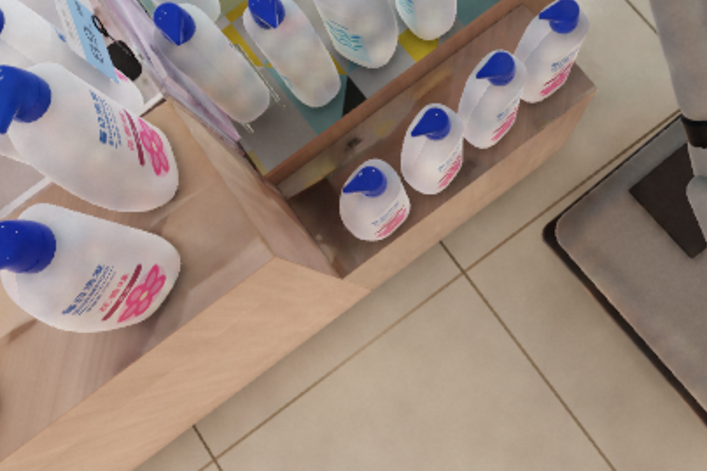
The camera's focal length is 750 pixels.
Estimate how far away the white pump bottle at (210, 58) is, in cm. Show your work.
Physical span ≈ 6.0 cm
Endpoints: (189, 80), (229, 40)
Span in pixels = √((229 - 189)² + (80 - 40)²) = 57 px
Depth = focal length × physical span / span in pixels = 750 × 6.0 / 57 = 78.9 cm
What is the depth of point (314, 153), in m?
1.119
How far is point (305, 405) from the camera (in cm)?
144.8
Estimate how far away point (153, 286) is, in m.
0.662
